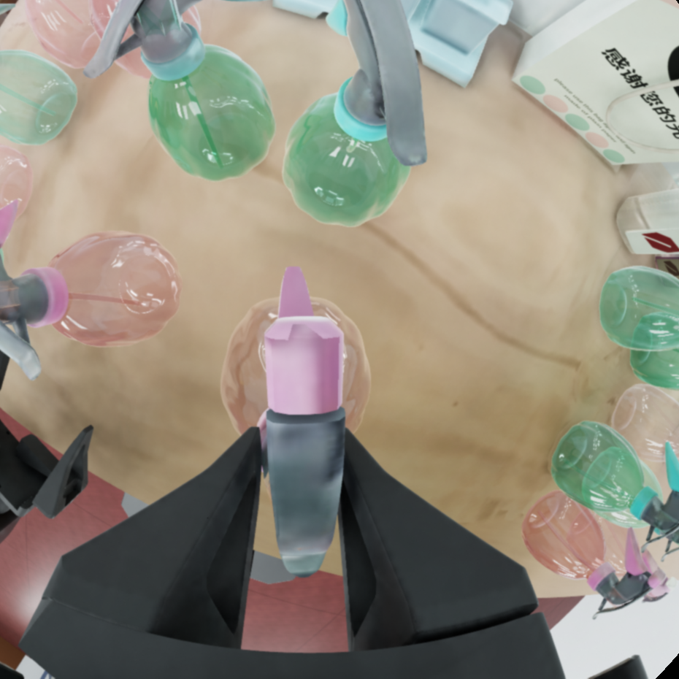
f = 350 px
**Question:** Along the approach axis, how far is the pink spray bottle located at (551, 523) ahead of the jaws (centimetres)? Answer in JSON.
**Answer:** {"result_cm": 7.5}

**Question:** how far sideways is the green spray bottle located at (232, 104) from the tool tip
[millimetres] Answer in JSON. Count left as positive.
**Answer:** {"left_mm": 40}

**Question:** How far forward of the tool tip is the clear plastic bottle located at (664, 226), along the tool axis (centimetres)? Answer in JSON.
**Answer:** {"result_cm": 13.7}

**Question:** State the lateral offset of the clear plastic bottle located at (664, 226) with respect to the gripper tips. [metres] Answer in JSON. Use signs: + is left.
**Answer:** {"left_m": -0.353}

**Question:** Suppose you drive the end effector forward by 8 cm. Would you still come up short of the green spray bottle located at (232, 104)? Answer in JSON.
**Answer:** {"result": true}

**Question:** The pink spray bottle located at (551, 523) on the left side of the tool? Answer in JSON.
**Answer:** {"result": false}

